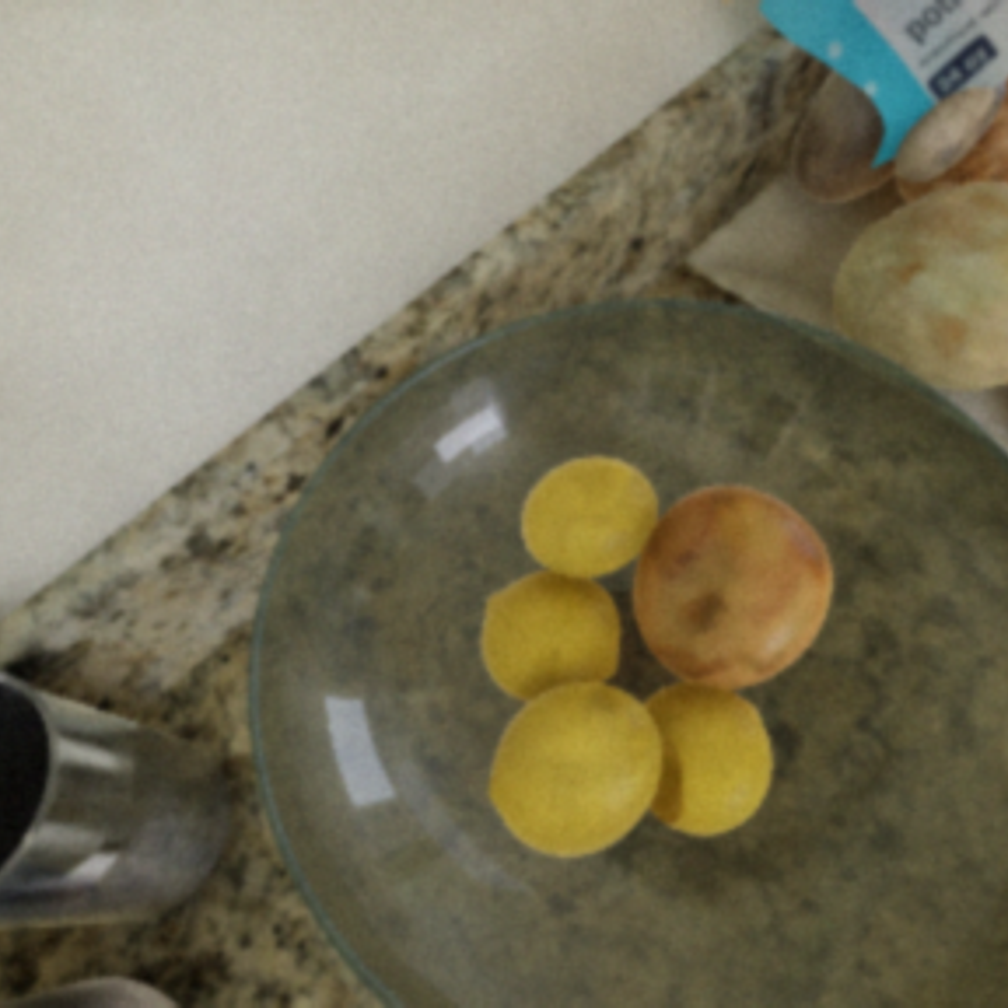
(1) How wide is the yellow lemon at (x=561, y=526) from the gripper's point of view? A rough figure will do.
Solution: 0.06 m
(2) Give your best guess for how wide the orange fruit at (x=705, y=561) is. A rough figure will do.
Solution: 0.08 m
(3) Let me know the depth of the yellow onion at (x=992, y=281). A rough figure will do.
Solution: 0.31 m
